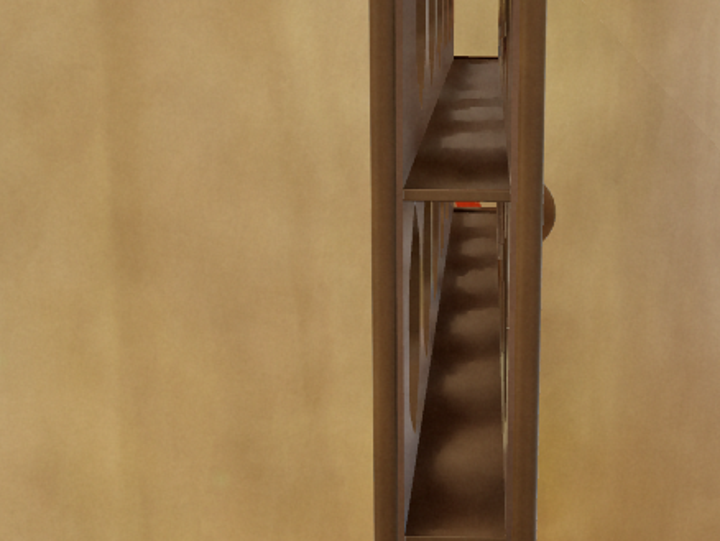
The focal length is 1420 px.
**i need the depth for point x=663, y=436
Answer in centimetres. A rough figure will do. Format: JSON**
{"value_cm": 39}

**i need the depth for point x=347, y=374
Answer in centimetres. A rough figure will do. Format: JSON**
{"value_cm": 39}

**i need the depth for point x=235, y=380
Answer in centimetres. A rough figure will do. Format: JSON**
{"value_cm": 40}

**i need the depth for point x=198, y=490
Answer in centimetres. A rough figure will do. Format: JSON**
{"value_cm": 40}

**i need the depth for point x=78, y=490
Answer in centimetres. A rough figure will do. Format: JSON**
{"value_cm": 41}

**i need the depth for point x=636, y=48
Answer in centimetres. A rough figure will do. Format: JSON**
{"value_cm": 37}

